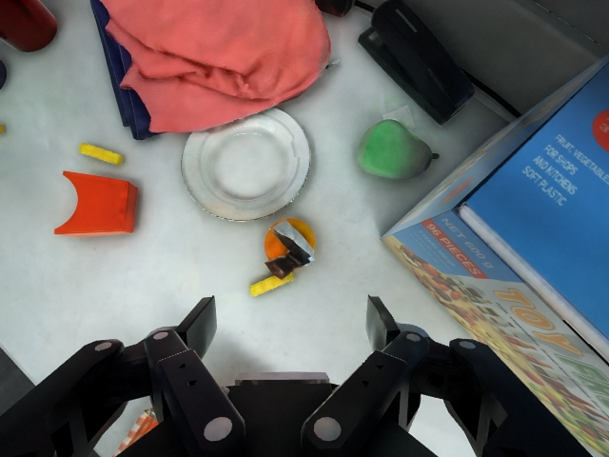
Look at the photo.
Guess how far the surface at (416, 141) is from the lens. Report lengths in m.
0.296 m

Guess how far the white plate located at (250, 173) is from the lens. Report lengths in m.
0.334 m

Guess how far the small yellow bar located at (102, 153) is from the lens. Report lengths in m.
0.332 m

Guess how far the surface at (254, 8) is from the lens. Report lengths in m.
0.295 m

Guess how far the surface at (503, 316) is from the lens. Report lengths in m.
0.211 m

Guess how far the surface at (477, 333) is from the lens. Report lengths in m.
0.286 m

